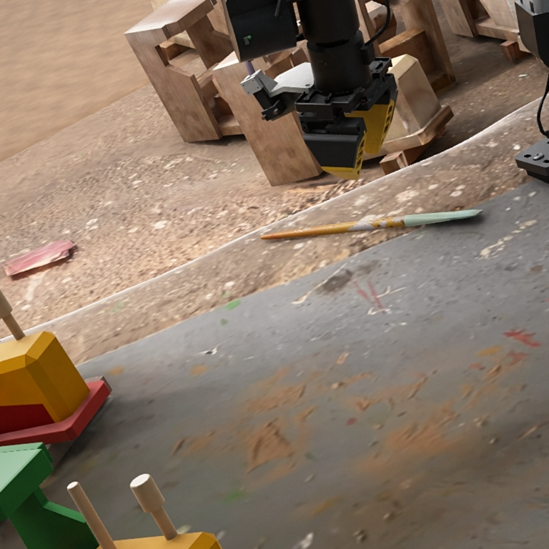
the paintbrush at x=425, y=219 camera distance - 2.24 m
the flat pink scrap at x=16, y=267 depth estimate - 2.67 m
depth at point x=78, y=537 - 1.76 m
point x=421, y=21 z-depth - 2.73 m
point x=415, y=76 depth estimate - 2.53 m
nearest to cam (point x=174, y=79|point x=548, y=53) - Point x=548, y=53
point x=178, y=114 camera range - 2.90 m
